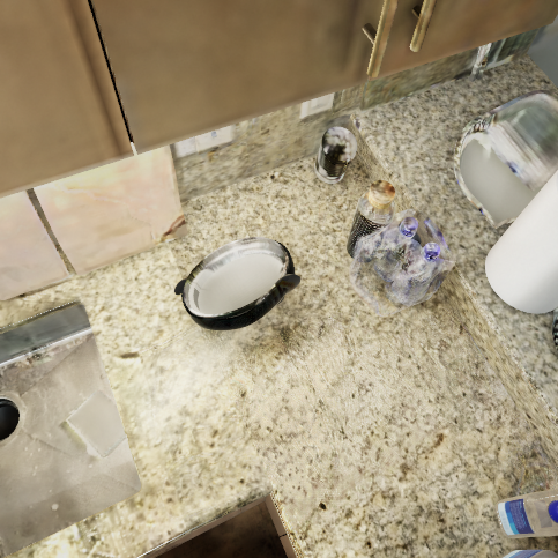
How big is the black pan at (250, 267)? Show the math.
Real size ~ 21.4 cm
Edges: (190, 316), (288, 250)
Size in pixels = sqrt((288 - 190)**2 + (316 - 250)**2) = 118 px
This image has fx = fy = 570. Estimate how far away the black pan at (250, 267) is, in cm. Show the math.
Distance = focal length * real size / size in pixels = 570 * 21.4 / 118 = 103.4 cm
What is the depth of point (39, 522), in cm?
105.1
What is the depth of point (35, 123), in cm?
48.4
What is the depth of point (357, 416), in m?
1.029
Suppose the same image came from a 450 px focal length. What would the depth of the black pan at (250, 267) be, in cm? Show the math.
Distance = focal length * real size / size in pixels = 450 * 21.4 / 118 = 81.6 cm
